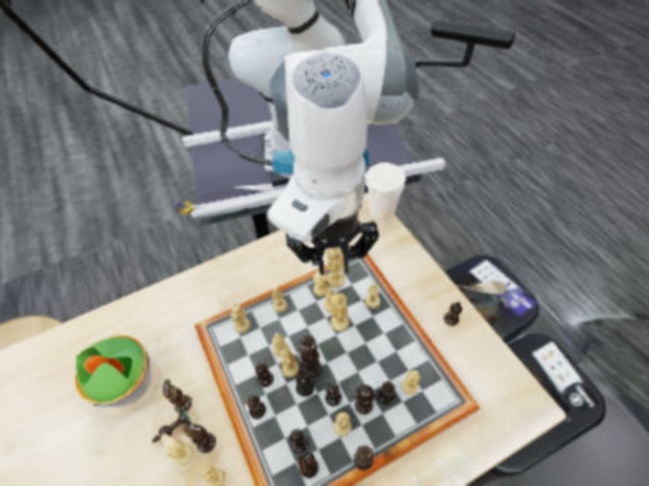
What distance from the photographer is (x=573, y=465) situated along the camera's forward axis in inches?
62.20

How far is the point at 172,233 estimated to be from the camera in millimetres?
2266

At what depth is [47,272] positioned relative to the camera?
2.139 meters

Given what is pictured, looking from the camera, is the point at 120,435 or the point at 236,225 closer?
the point at 120,435

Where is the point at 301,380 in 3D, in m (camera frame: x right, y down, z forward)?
(-0.036, 0.219, 0.702)

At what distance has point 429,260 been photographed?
93.2 centimetres

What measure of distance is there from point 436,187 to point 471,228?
1.039 feet

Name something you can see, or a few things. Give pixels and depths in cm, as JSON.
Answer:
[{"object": "bowl", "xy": [101, 386], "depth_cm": 71.3}]

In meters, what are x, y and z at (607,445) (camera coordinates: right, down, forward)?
(1.025, 0.736, 1.616)

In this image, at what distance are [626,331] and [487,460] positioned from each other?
5.107 ft

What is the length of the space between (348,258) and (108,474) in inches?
20.35

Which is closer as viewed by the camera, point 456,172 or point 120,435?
point 120,435

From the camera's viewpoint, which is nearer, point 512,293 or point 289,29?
point 289,29

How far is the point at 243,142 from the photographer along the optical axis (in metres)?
1.375

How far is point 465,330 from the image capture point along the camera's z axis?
0.834 m

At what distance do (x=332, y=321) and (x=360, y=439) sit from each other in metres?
0.209

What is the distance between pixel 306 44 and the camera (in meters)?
0.921

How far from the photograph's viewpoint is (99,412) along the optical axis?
76.0 cm
